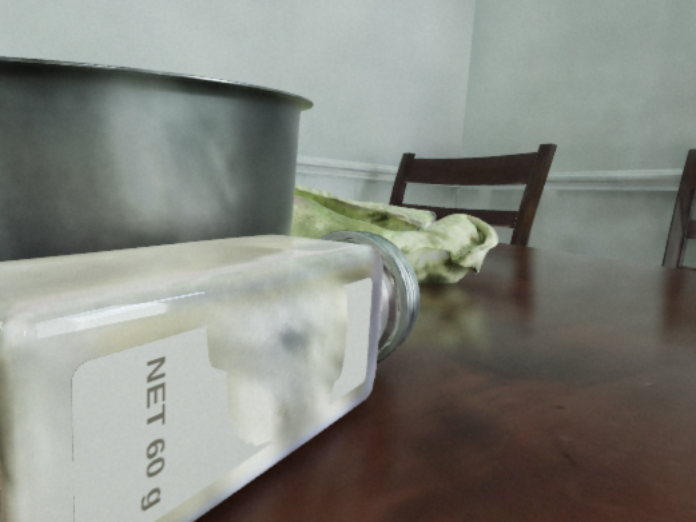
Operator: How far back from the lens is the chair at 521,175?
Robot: Approx. 88.2 cm.
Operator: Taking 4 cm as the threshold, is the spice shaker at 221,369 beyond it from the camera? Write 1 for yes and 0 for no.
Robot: 1
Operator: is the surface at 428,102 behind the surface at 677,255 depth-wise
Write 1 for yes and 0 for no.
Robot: 1
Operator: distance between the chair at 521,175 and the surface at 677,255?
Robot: Approx. 33.1 cm.
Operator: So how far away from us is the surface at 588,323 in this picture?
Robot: Approx. 21.0 cm.
